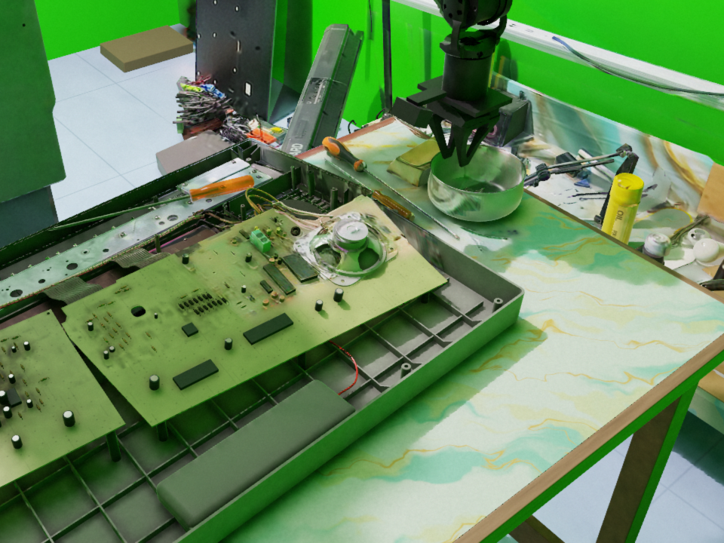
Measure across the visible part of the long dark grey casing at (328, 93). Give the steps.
True span ≈ 12.6 cm
Endpoints: (305, 84), (346, 100)
Span in pixels = √((346 − 305)² + (100 − 84)²) = 44 px
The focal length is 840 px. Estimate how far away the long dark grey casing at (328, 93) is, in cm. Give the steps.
Distance from the camera = focal length × true span / span in pixels = 840 × 12.6 / 44 = 240.5 cm
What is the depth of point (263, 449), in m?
0.779
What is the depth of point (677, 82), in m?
1.619
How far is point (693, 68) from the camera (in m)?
1.922
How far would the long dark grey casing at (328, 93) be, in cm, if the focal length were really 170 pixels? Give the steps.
Distance from the camera = focal length × true span / span in pixels = 170 × 12.6 / 44 = 48.7 cm
